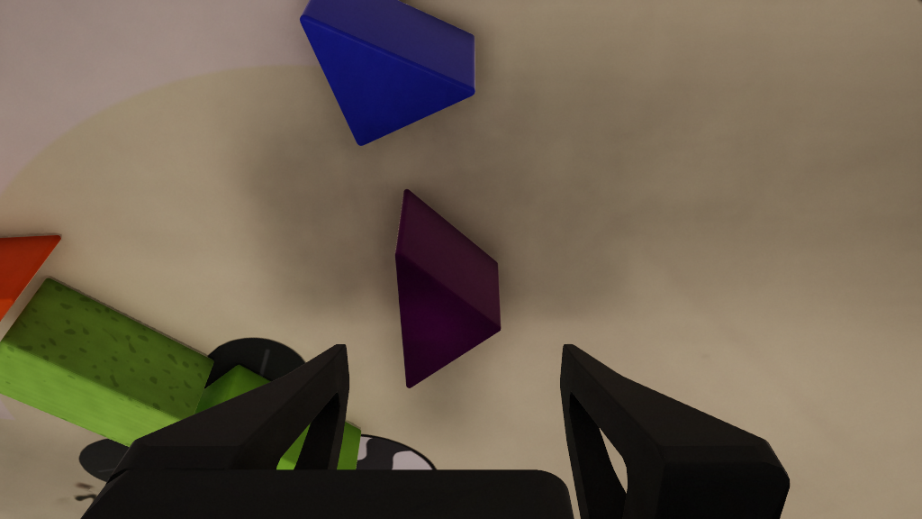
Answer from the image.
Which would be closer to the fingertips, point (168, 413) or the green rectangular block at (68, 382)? Point (168, 413)
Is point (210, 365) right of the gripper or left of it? Left
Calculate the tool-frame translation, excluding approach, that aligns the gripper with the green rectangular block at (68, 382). 11.9 centimeters to the left; 1.5 centimeters down
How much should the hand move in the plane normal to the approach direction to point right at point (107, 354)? 11.1 centimeters to the left; 1.2 centimeters down
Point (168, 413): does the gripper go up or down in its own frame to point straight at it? Down
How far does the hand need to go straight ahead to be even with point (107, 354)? 2.2 centimeters
